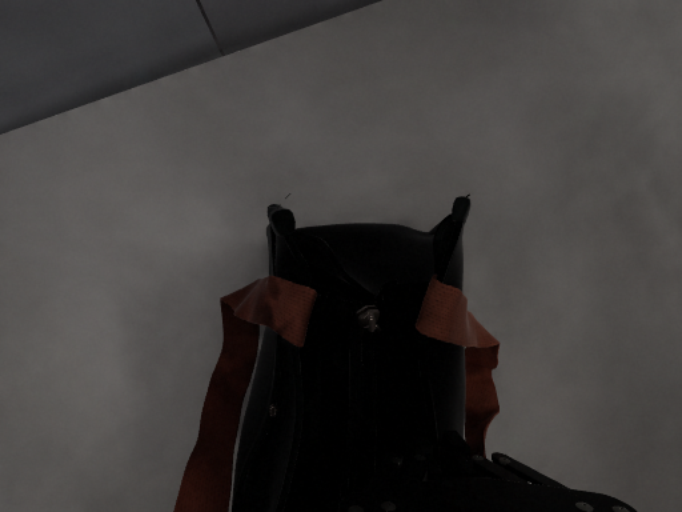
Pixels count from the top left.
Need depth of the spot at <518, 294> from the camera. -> 0.369 m
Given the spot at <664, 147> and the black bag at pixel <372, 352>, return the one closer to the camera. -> the black bag at pixel <372, 352>
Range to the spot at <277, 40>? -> 0.391 m
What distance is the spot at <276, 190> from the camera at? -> 0.375 m
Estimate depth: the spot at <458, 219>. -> 0.170 m
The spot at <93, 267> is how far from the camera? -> 0.364 m
